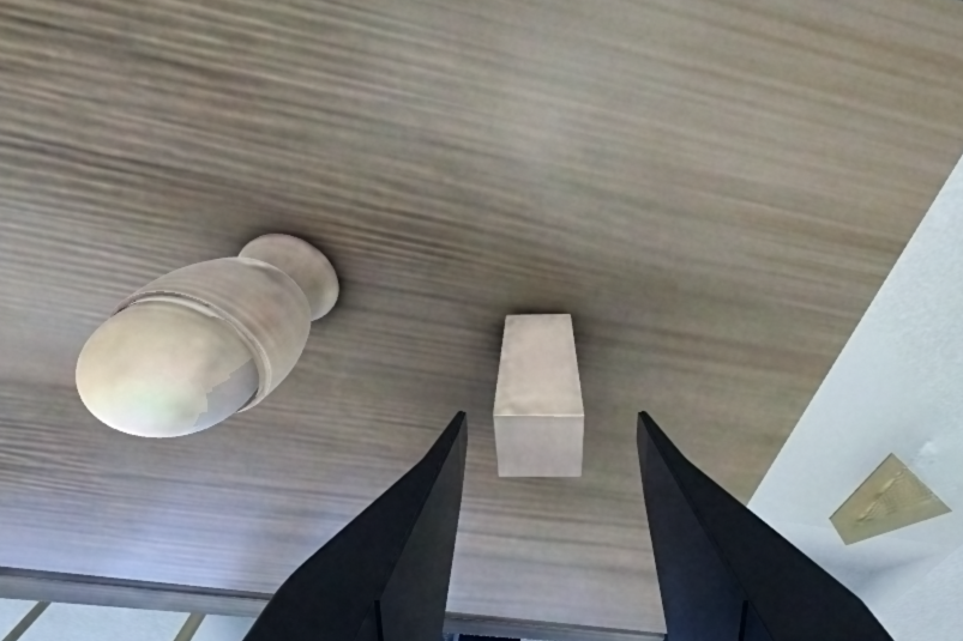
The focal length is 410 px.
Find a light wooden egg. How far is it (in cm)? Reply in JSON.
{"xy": [149, 380], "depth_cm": 10.2}
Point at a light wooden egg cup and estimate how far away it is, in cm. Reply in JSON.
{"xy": [278, 332], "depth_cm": 13.0}
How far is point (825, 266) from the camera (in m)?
0.176
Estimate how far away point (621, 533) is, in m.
0.262
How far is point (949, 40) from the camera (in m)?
0.138
